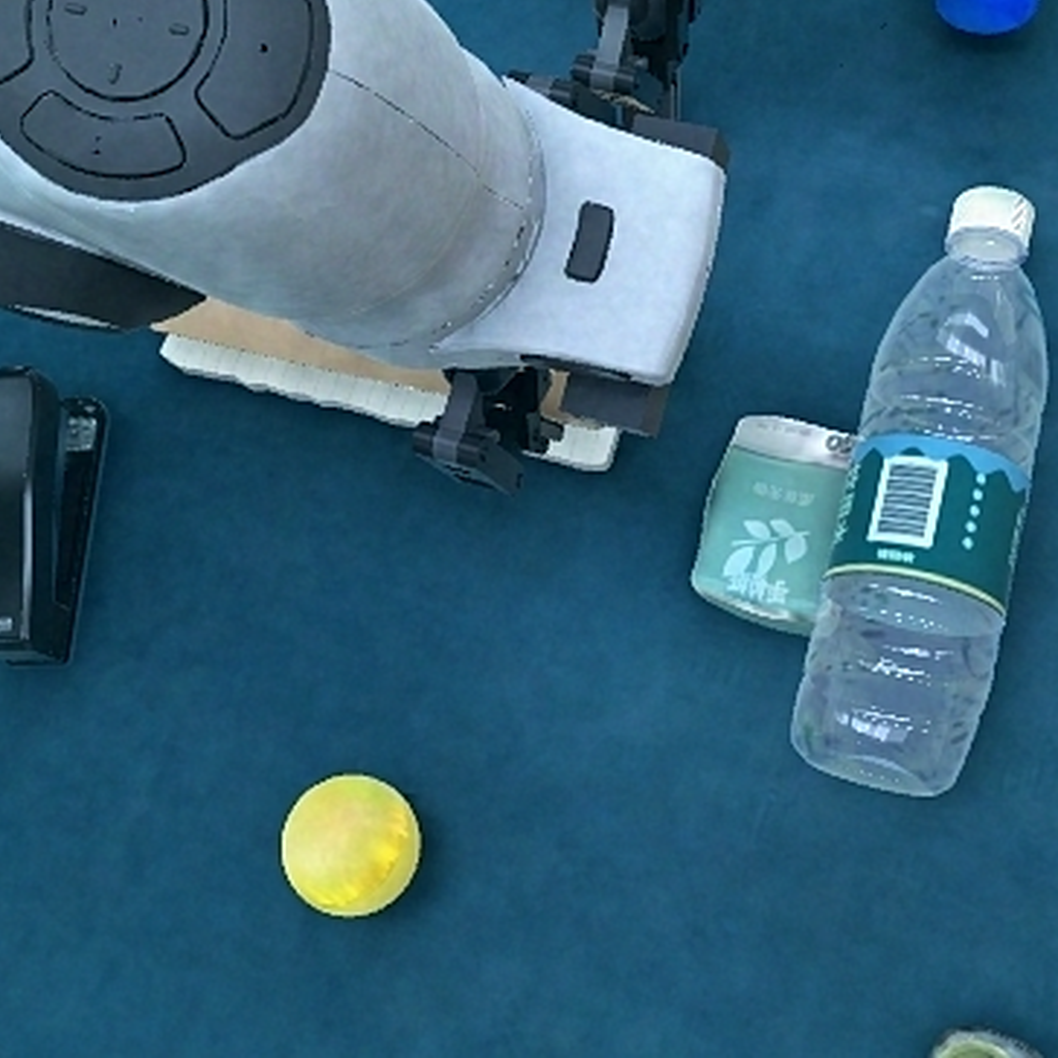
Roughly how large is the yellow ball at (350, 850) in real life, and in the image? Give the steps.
Real size: about 4.9 cm
Edge pixels: (350, 776), (350, 915)
Size in pixels = 915 - 776 = 139 px
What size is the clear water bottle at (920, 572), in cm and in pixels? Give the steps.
Real size: about 21.7 cm
Edge pixels: (872, 787), (998, 226)
Size in pixels = sqrt((998 - 872)^2 + (787 - 226)^2) = 575 px
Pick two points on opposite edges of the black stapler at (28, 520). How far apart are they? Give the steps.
Real size: about 11.8 cm
Edge pixels: (7, 662), (50, 381)
Size in pixels = sqrt((50 - 7)^2 + (662 - 381)^2) = 284 px
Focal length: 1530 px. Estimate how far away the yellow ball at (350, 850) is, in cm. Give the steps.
Depth = focal length * real size / size in pixels = 1530 * 4.9 / 139 = 53.9 cm
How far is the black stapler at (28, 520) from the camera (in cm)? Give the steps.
Depth = focal length * real size / size in pixels = 1530 * 11.8 / 284 = 63.6 cm
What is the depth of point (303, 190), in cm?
30.9
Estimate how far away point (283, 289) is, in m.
0.343
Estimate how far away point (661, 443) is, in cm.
63.2
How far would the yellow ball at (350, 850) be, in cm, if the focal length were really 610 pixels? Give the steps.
Depth = focal length * real size / size in pixels = 610 * 4.9 / 139 = 21.5 cm
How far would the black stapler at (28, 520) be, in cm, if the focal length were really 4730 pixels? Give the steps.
Depth = focal length * real size / size in pixels = 4730 * 11.8 / 284 = 196.5 cm
